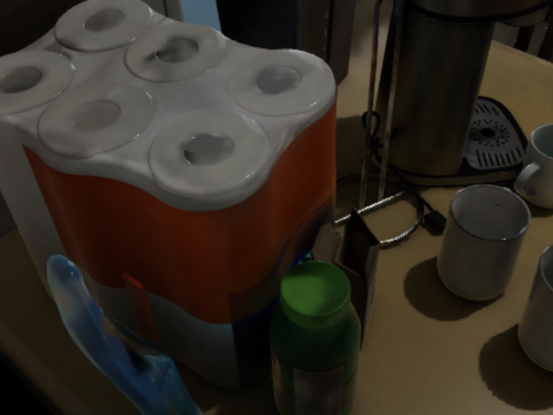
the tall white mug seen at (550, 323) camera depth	0.679 m.
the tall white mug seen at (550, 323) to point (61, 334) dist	0.532 m.
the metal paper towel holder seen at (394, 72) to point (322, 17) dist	0.209 m.
